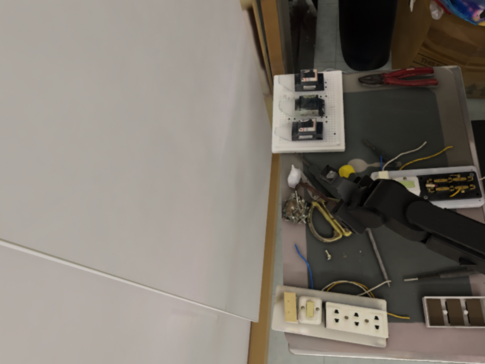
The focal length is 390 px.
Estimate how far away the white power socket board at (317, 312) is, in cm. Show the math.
Real size ≈ 23.2 cm
Endpoints: (274, 305), (387, 324)
Size in the image = √((387 - 274)² + (324 - 305)²) = 115 px
Distance = focal length × real size / size in the image = 390 × 23.2 / 115 = 78.7 cm
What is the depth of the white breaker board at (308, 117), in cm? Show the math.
Real size ≈ 21.6 cm
Endpoints: (308, 69), (308, 152)
Size in the image = 152 - 69 = 83 px
Distance = focal length × real size / size in the image = 390 × 21.6 / 83 = 101.5 cm
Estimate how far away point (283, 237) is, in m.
0.928
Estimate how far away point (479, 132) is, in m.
1.413
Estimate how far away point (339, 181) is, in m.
0.762
